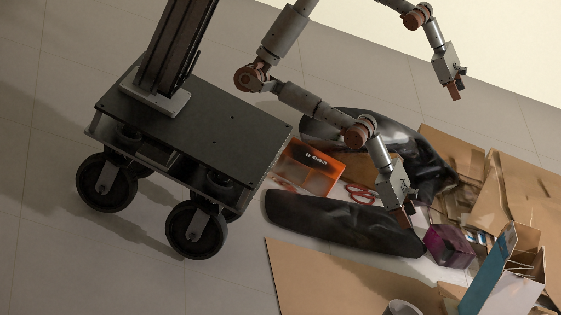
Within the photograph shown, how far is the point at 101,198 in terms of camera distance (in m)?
5.057

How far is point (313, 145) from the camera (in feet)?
19.259

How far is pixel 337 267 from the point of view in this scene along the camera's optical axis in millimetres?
5401

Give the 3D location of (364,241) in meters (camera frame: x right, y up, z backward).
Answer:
(0.277, -0.279, -5.575)

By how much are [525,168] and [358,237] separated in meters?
0.892

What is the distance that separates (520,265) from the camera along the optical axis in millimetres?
5387

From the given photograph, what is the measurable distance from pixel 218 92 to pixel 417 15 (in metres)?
0.656

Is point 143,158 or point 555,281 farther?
point 555,281

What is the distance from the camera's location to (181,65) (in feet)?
16.072

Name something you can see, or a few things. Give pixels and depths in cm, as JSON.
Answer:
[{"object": "dark purple box", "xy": [450, 241], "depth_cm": 568.4}, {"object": "black bag", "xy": [344, 228], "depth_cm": 557.8}, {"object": "red-handled scissors", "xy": [372, 202], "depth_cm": 584.7}, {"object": "orange package", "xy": [293, 167], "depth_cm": 571.8}]

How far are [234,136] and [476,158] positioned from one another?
57.99 inches

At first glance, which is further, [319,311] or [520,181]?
[520,181]

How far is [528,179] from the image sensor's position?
6117 millimetres

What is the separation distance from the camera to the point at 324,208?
563.0 cm

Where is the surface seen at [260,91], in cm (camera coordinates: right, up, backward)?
(-5.1, 16.8, -428.5)

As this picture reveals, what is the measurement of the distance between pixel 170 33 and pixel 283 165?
97.4cm

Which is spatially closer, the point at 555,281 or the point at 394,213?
the point at 394,213

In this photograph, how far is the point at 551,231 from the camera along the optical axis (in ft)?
19.642
